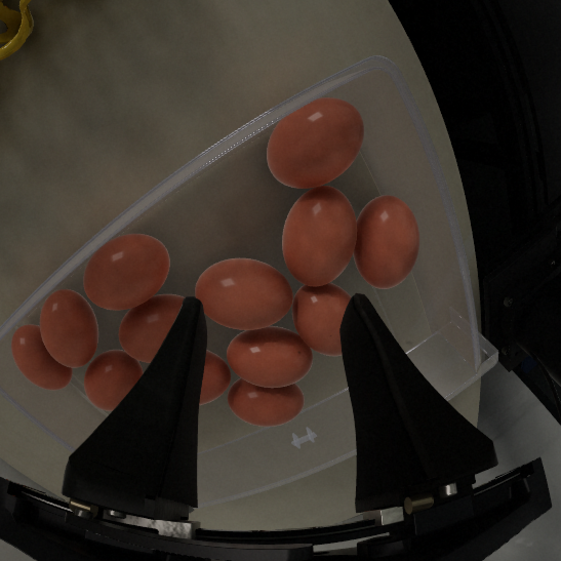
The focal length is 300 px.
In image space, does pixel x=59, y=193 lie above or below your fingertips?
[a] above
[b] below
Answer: [a]
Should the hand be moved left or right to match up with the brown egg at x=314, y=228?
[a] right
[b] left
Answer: [a]
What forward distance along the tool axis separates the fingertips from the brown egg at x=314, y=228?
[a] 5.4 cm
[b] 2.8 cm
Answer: [a]
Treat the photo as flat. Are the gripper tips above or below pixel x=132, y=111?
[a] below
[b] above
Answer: [a]
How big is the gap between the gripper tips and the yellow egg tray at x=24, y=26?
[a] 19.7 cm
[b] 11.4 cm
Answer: [a]
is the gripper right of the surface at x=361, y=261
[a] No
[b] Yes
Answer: [a]
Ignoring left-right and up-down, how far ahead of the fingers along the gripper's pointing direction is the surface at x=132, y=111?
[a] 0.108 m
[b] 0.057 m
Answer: [a]
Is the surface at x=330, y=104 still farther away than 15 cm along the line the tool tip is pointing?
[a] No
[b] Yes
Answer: [a]
